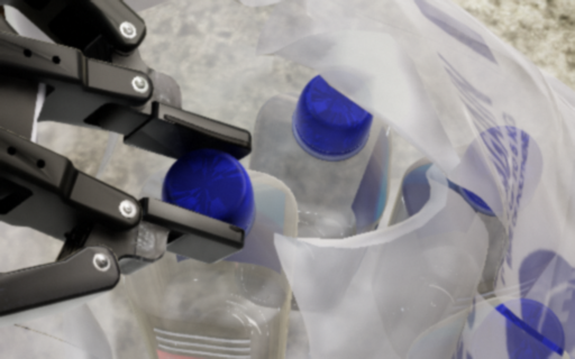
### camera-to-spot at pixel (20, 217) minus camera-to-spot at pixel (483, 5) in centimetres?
-34.4 centimeters.

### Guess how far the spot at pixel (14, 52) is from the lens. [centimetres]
31.2 centimeters.

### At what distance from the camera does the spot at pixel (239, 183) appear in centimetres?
35.6 centimeters.

